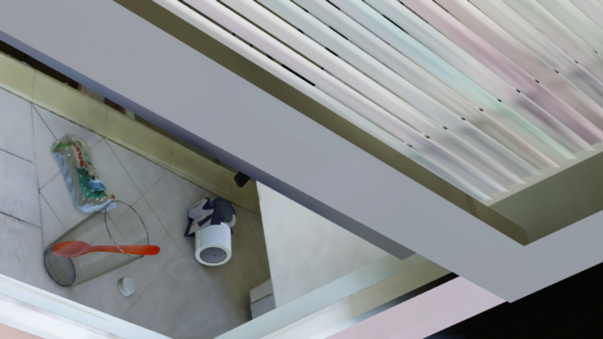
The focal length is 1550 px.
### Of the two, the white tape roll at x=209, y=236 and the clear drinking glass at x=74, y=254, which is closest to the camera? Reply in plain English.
The clear drinking glass, by the look of it.

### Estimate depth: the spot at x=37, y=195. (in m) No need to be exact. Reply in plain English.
The camera is 2.2 metres from the spot at x=37, y=195.

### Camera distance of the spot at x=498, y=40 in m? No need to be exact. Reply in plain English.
1.4 metres.

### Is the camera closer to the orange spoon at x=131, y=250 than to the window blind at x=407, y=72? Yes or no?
no

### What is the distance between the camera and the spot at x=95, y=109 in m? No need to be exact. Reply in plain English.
2.4 metres or so.

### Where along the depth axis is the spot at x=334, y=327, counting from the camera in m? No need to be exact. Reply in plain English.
It's roughly 1.7 metres from the lens.

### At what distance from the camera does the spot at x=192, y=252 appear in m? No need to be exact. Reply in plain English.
It's roughly 2.5 metres from the lens.

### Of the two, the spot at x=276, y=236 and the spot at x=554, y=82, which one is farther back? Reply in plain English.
The spot at x=276, y=236 is deeper.

